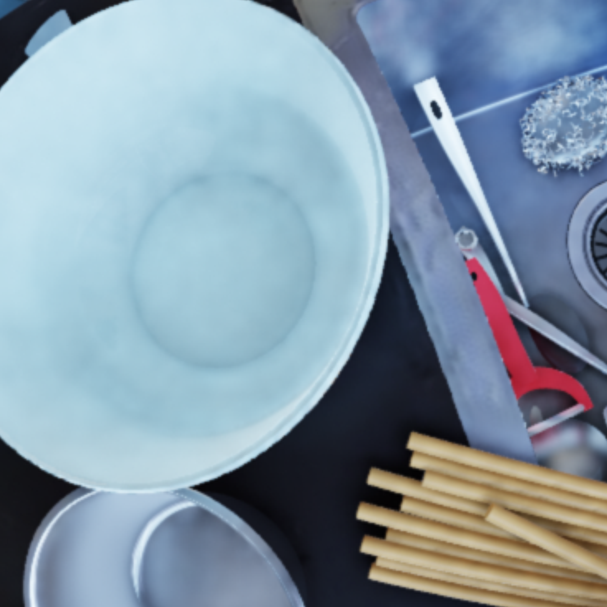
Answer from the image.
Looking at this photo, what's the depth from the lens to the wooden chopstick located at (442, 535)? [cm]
Its depth is about 23.6 cm.
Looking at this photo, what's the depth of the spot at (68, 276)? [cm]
Its depth is about 27.5 cm.
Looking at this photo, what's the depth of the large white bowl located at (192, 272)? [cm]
Its depth is about 28.5 cm.
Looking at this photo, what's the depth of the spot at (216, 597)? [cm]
Its depth is about 26.5 cm.
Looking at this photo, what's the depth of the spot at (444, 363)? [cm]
Its depth is about 25.5 cm.
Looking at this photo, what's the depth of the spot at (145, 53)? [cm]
Its depth is about 22.9 cm.
